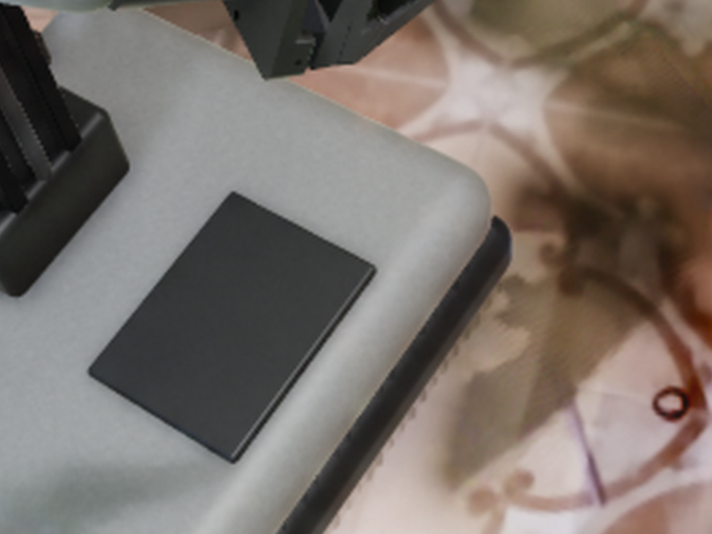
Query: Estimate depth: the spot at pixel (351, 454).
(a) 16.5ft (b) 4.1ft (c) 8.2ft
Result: (b) 4.1ft
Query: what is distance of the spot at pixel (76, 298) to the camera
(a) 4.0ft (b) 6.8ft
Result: (a) 4.0ft
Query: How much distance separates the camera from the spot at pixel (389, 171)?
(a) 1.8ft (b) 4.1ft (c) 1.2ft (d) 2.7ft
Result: (b) 4.1ft
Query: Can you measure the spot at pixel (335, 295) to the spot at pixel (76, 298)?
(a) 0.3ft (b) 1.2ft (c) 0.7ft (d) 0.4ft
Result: (c) 0.7ft
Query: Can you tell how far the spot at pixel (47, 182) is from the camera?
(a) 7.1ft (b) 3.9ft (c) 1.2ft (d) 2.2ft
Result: (b) 3.9ft
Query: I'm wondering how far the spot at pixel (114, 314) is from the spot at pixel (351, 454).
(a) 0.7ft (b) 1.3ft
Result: (a) 0.7ft
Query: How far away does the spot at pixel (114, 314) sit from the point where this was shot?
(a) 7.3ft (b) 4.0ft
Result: (b) 4.0ft
